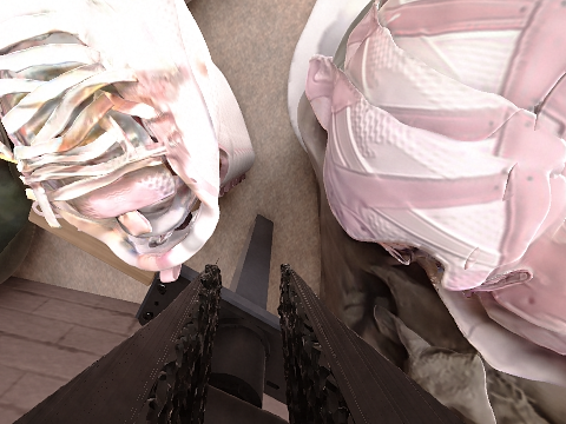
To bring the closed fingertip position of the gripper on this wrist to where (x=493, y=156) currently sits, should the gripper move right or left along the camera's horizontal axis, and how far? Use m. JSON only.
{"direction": "right", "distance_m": 0.111}

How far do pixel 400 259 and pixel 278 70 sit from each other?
1.521 ft

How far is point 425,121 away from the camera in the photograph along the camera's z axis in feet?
0.467

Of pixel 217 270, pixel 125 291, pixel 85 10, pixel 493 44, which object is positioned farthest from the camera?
pixel 125 291

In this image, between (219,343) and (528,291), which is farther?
(219,343)

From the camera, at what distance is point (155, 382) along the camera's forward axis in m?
0.039

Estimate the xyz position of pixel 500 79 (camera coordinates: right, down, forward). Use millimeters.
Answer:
(98, -61, 137)

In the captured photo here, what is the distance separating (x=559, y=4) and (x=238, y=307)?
27.4cm

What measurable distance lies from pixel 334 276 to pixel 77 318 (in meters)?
0.631

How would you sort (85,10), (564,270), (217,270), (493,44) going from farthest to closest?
(564,270), (493,44), (85,10), (217,270)

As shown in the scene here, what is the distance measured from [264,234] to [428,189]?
1.262 ft

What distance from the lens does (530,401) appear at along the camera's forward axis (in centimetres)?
29.7

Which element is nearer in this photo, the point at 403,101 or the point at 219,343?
the point at 403,101

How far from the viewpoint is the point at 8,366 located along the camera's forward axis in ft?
1.435

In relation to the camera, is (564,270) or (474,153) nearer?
(474,153)

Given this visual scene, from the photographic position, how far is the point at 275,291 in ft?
2.193

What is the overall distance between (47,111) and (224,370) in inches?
7.98

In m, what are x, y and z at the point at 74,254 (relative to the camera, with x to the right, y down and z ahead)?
(-0.575, 0.119, 0.632)

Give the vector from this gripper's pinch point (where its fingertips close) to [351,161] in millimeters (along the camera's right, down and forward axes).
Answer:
(54, -57, 72)

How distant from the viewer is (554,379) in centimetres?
22.3

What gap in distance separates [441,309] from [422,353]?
0.053 m

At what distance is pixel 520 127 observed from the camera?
5.39 inches

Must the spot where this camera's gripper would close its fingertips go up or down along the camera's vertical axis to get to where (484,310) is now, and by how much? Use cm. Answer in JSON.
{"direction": "down", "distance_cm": 6.1}

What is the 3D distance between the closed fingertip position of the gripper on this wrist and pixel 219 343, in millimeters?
157

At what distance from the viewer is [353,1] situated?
49.7cm

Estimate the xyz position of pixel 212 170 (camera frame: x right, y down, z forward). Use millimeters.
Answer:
(-55, -31, 190)

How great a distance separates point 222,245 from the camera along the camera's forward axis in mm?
631
